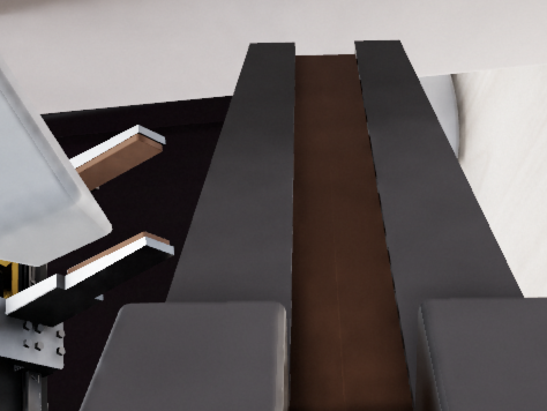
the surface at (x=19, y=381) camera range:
0.439 m
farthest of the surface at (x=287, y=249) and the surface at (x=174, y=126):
the surface at (x=174, y=126)
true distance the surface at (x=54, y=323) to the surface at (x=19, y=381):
0.029 m
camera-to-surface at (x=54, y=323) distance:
0.443 m
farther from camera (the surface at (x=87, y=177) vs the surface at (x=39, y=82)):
the surface at (x=87, y=177)
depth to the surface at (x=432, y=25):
0.148 m
